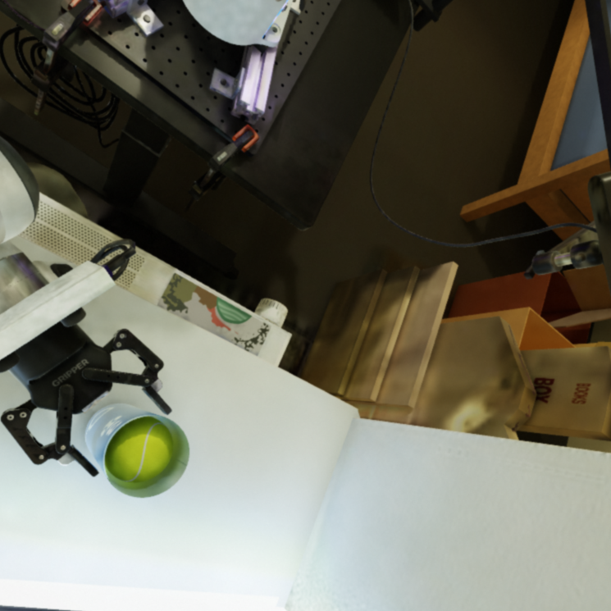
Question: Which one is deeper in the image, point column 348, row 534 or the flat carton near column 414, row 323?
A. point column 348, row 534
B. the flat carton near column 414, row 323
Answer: B

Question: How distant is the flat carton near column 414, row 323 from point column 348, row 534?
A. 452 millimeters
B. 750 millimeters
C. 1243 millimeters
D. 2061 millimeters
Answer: B

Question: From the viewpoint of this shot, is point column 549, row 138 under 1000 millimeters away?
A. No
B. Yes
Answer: A

